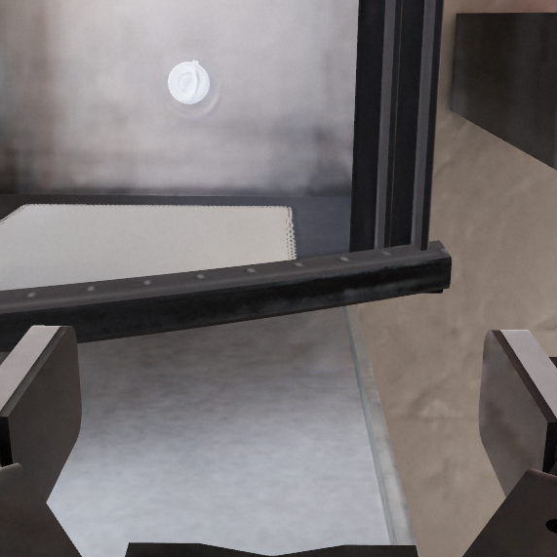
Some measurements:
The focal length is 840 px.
- Depth reading at the white disc at 186,82, in cm?
- about 60.7 cm
- How far does pixel 313,83 lie from the point of view of this shot, in cm?
- about 61.2 cm
- Is pixel 18,139 out past 30 cm from the camera? Write 1 for yes and 0 for no.
- 1
- Measure the straight-line distance from pixel 399,280 to the white disc at 186,82. Report lengths in cm.
- about 26.0 cm
- What is the distance between pixel 135,71 and pixel 313,83, measured point to point, in cm?
- about 13.0 cm
